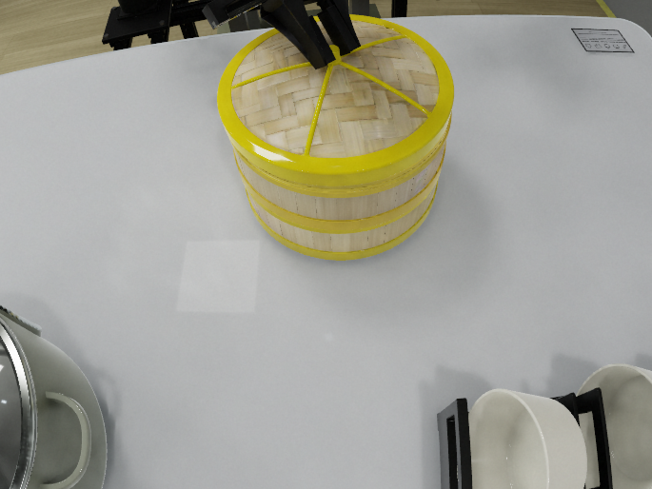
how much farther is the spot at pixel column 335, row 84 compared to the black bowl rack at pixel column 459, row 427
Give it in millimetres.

54

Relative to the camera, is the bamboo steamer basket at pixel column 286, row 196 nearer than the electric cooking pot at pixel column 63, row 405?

no

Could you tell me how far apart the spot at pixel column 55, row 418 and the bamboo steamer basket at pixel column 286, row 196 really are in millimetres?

259

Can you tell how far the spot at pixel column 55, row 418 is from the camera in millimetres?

301

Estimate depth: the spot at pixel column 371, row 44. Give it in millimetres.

405

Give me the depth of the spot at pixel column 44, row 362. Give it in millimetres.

324

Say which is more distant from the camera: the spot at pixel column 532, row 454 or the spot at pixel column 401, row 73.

spot at pixel column 401, row 73

